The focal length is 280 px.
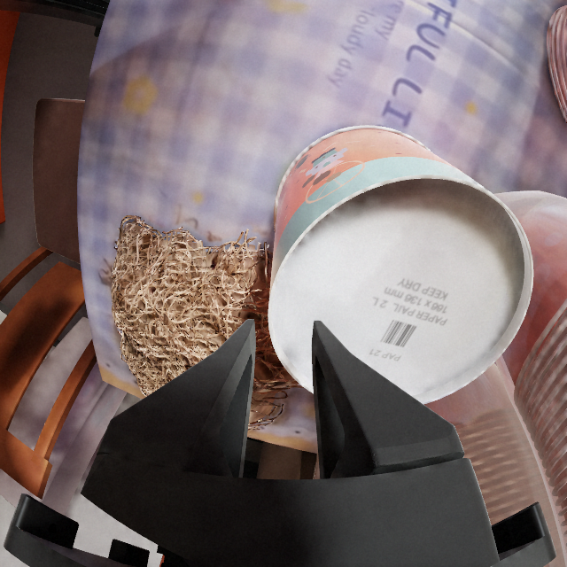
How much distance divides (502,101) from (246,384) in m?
0.281

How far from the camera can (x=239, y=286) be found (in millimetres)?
233

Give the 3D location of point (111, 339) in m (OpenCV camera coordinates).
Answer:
(-0.253, 0.083, 0.360)

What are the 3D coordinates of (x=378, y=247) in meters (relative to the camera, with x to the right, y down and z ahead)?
(0.038, -0.014, 0.110)

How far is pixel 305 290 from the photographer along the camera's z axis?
124 millimetres

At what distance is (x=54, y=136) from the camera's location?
18.59 inches

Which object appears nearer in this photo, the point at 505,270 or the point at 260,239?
the point at 505,270

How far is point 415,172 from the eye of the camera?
8.9cm

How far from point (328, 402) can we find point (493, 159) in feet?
0.790

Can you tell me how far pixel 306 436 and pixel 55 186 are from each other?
819 mm

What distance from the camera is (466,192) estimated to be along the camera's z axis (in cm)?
9.3

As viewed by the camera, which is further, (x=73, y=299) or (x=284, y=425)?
(x=73, y=299)

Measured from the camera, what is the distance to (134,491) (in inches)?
1.32

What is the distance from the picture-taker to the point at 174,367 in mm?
274

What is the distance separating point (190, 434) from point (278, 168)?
0.213 metres

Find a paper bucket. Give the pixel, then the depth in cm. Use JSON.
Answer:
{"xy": [458, 263], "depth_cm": 10.8}

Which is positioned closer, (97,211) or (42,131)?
(97,211)

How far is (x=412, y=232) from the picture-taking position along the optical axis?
105mm

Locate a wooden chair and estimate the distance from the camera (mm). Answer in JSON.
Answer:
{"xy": [19, 359], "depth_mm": 420}
